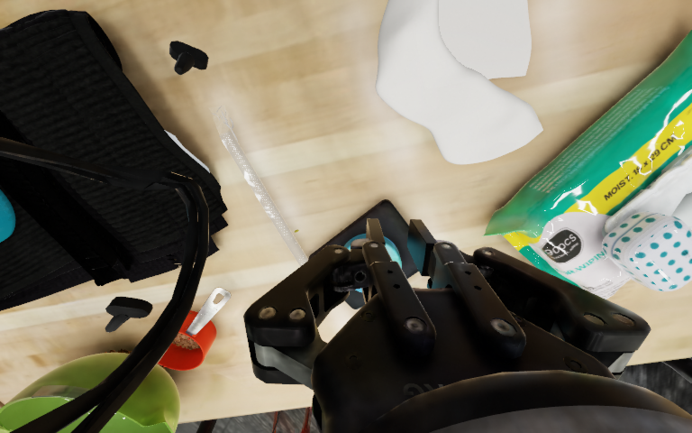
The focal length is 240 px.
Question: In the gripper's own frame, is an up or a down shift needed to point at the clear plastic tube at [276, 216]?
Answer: down

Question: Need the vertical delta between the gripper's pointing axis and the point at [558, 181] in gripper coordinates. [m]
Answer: up by 0.022

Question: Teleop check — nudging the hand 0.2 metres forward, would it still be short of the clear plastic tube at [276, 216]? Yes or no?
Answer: no

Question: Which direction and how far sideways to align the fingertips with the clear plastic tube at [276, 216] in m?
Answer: left by 0.107

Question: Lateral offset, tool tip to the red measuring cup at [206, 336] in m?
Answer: left by 0.215

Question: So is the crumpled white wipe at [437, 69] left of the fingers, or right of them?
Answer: right

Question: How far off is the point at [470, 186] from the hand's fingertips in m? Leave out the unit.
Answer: 0.142

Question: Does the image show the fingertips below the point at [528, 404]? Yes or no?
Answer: no

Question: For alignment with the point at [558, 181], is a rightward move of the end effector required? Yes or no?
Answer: yes

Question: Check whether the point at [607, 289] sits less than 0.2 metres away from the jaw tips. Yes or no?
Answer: no

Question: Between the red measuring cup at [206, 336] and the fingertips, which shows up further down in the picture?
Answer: the red measuring cup at [206, 336]

